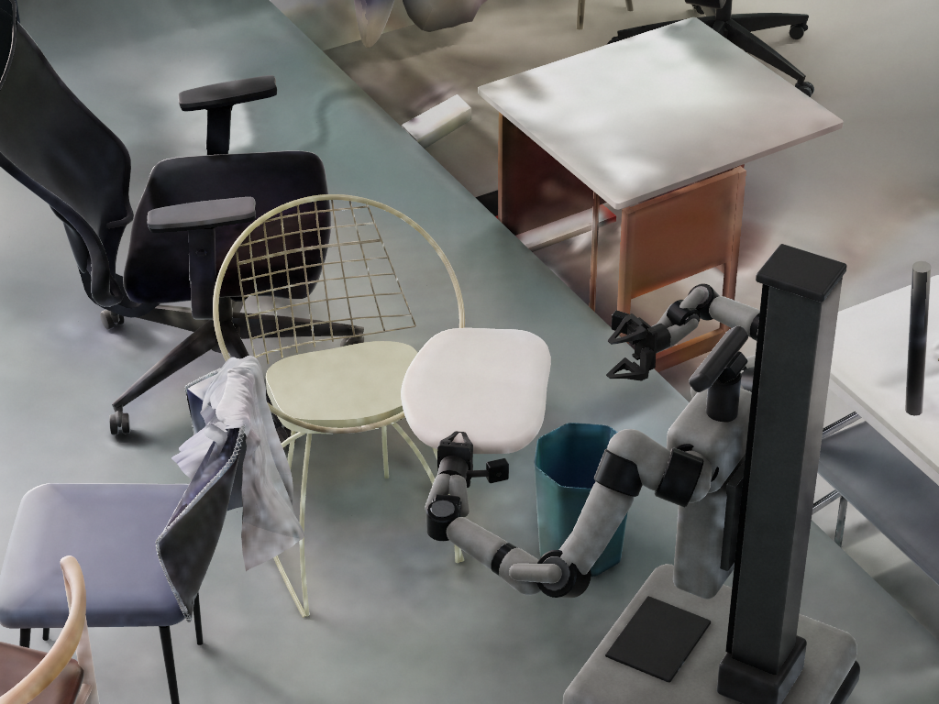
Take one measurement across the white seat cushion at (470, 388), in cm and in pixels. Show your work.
True size ~ 30.0 cm
Opposite edges: (403, 380), (546, 397)
Size in pixels = sqrt((546 - 403)**2 + (397 - 380)**2) = 144 px
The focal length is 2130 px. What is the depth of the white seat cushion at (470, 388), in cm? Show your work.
Depth = focal length * true size / size in pixels = 2130 * 30.0 / 144 = 443.8 cm
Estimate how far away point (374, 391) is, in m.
4.675
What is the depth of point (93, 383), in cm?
541.9
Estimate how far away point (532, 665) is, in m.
4.644
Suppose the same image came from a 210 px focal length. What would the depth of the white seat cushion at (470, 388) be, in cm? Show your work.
Depth = focal length * true size / size in pixels = 210 * 30.0 / 144 = 43.8 cm
